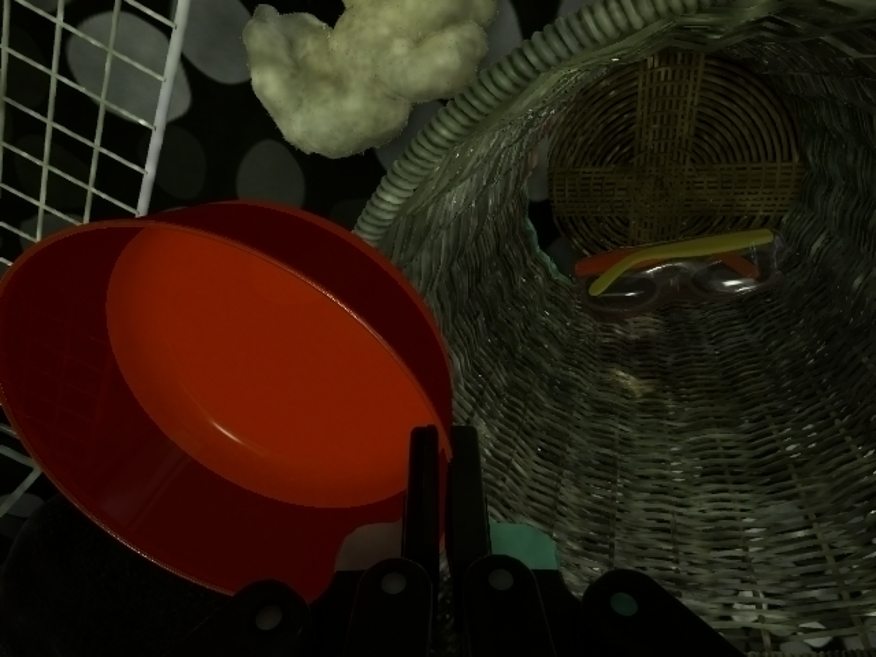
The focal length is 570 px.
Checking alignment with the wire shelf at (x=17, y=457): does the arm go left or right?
left

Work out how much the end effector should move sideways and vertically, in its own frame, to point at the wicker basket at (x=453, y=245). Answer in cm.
right 0.6 and down 1.3

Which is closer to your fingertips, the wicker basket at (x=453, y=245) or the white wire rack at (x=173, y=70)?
wicker basket

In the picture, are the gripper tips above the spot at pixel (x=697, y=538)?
yes

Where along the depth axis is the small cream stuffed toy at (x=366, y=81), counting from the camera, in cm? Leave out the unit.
35.8

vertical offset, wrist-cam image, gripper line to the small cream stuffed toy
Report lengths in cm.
up 5.2

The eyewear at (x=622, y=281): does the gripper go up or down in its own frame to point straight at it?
down

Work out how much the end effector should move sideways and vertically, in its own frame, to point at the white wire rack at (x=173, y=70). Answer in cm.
left 13.5 and up 6.5

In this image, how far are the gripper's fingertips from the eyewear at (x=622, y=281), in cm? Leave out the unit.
31.2

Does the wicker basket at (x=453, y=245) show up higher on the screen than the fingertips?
yes

